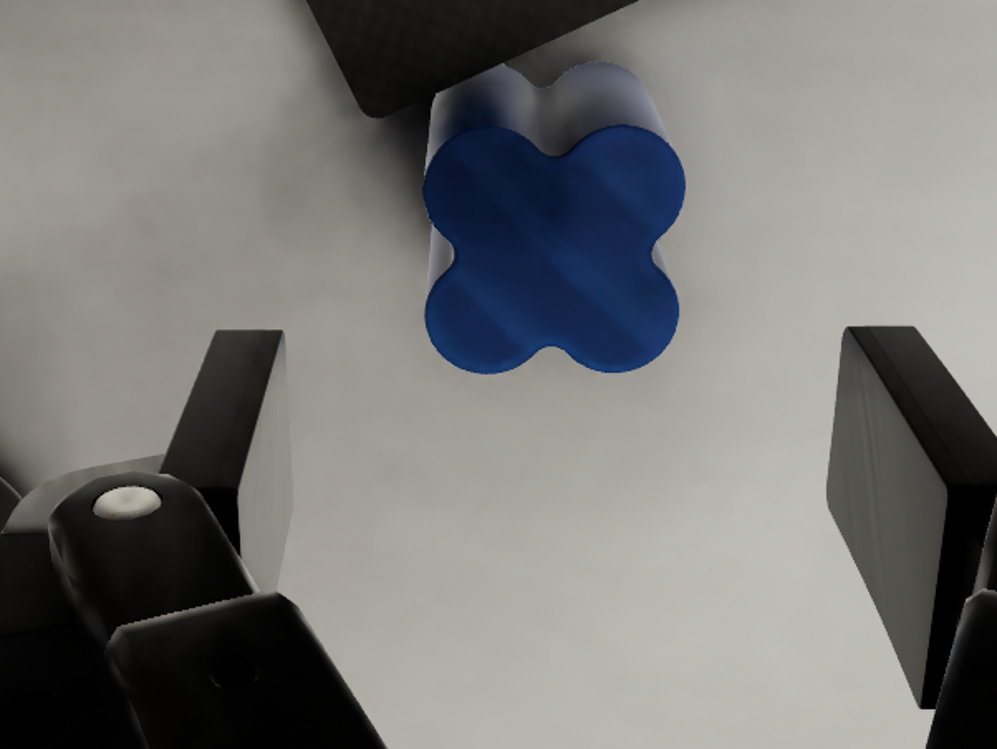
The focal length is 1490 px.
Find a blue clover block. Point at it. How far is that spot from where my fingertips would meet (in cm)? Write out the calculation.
Where the fingertips would meet: at (559, 397), depth: about 16.4 cm
Blue clover block: at (514, 164), depth: about 19.9 cm
Forward = object depth - fingertip depth = 19.9 - 16.4 = 3.5 cm
Right of the fingertips: about -0.4 cm
Down from the fingertips: about -3.0 cm
Straight-line distance = sqrt(forward^2 + right^2 + down^2) = sqrt(3.5^2 + (-0.4)^2 + (-3.0)^2) = 4.6 cm
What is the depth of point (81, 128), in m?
0.240
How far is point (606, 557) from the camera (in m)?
0.270
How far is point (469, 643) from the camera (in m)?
0.277
